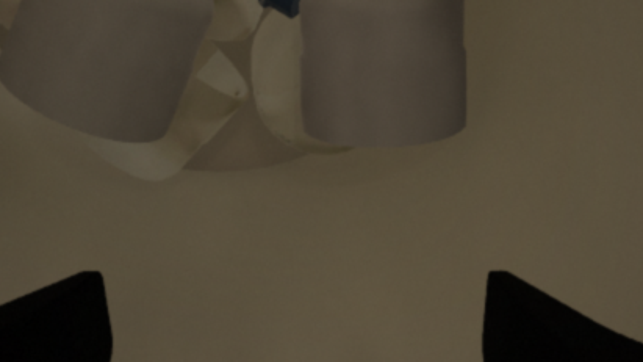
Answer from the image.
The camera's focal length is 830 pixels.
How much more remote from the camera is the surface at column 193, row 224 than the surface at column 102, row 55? 0.081 m
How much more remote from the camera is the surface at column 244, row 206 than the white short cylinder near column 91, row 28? 0.101 m
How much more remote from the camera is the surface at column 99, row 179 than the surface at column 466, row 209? 0.087 m
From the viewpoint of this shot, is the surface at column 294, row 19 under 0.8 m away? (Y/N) Y
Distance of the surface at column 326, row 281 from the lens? 0.288 m
